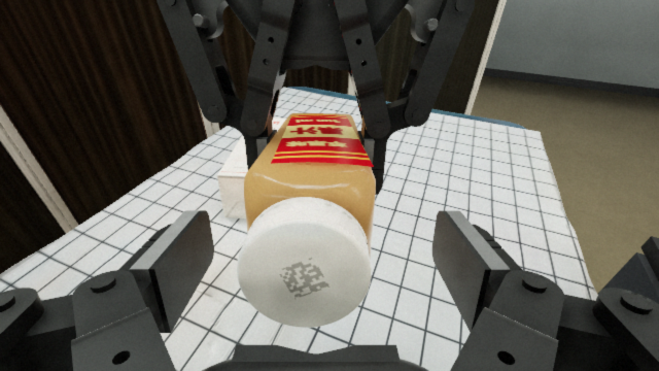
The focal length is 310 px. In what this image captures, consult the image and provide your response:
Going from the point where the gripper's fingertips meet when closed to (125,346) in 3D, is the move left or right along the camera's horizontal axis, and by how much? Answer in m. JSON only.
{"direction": "left", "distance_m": 0.031}

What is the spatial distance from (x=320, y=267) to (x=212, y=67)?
107 millimetres

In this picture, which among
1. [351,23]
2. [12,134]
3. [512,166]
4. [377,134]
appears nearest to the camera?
[351,23]

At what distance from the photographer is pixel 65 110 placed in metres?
0.855

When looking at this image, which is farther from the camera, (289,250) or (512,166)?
(512,166)

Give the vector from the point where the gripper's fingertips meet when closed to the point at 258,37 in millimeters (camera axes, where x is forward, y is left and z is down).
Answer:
(8, 27, -78)

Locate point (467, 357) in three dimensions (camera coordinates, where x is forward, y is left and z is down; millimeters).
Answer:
(50, -22, 28)

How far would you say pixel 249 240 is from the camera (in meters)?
0.090

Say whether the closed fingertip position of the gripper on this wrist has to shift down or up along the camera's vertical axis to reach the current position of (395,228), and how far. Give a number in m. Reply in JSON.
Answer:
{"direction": "down", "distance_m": 0.051}

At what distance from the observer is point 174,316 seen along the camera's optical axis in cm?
9.1

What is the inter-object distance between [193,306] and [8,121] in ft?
2.881

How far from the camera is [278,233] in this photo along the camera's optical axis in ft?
0.291

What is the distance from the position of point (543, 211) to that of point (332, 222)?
1.860 ft

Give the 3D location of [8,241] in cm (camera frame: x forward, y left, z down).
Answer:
(77.5, 80.1, 14.0)

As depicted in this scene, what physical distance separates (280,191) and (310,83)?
3.423 feet

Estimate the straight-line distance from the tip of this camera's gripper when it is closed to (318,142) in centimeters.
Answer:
4.0

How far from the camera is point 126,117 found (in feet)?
2.998

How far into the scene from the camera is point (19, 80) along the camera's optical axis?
0.785 m

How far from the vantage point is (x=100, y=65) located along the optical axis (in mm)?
821

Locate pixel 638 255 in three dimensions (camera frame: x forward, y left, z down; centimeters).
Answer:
(45.7, -45.5, 10.2)

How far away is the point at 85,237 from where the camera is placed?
456 mm

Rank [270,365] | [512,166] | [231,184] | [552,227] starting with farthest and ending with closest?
[512,166], [552,227], [231,184], [270,365]

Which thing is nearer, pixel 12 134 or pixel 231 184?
pixel 231 184

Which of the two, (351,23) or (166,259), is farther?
(351,23)

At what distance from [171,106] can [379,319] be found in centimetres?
87.6

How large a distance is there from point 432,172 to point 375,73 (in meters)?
0.508

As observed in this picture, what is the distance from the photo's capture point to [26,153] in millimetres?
875
